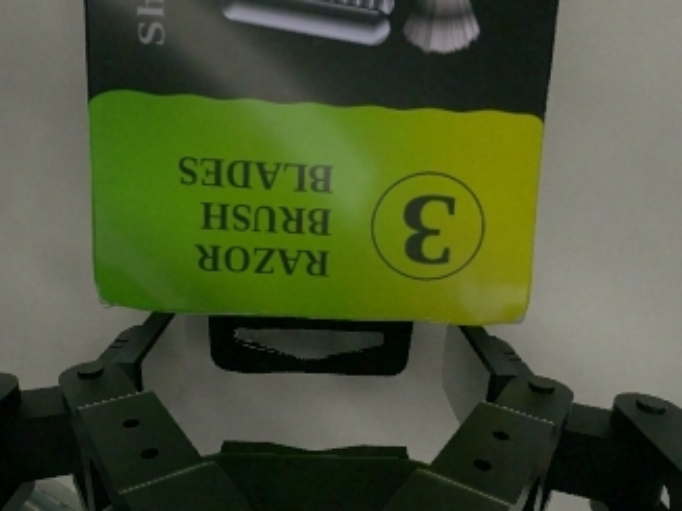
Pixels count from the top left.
What's the depth of the surface at (x=653, y=230) in this frame? (Unit: cm)
=> approx. 17.9 centimetres
Distance of the surface at (x=21, y=230) from the lens? (Unit: cm)
=> approx. 16.8 centimetres
Give the depth of the surface at (x=391, y=167) relative to the camera. (Unit: cm)
=> approx. 11.8 centimetres
Is the surface at (x=149, y=424) nearer than 4 centimetres to the camera or not?
=> no
the camera and the surface at (x=274, y=414) more than 30 centimetres apart?
=> no
